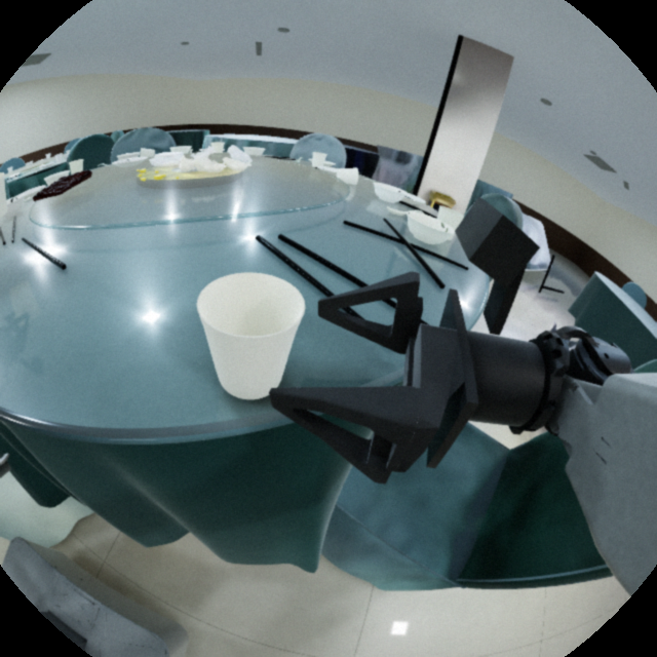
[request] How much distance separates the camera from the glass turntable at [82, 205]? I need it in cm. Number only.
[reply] 37.3
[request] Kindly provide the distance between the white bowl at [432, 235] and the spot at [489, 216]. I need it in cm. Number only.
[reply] 47.9
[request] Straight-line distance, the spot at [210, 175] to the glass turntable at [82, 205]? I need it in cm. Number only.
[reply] 35.2
